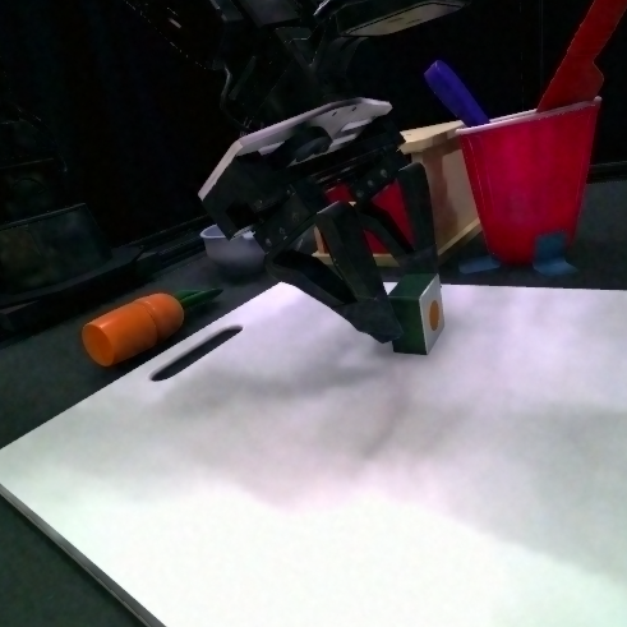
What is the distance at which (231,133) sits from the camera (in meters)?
0.86

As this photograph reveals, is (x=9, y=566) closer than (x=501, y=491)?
No

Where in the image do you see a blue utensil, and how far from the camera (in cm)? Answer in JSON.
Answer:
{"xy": [466, 113], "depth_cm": 34.3}

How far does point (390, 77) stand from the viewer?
2.110 feet

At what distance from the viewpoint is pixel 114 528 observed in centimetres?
18.0

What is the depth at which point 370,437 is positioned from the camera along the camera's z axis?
0.641ft

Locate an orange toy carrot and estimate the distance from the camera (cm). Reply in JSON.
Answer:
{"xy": [166, 312], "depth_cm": 35.7}

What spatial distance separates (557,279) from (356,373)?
6.98 inches

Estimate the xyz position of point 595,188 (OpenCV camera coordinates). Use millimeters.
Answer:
(334, -148, 514)

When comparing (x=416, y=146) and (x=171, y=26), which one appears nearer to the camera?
(x=171, y=26)

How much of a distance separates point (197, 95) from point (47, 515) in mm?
822

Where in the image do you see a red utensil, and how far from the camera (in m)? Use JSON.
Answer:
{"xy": [572, 78], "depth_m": 0.264}

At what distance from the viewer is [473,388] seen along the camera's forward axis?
8.30 inches

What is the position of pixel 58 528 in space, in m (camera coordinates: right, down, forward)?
(-0.108, 0.091, 0.187)

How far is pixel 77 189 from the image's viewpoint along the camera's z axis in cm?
71.0

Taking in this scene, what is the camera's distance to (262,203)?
0.19 m

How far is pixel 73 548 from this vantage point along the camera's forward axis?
17.5 centimetres

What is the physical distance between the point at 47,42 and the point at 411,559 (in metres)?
0.84

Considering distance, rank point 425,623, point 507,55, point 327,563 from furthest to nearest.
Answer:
point 507,55
point 327,563
point 425,623

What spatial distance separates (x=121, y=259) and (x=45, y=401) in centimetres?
27.2

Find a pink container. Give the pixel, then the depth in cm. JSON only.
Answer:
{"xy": [515, 169], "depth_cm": 30.6}
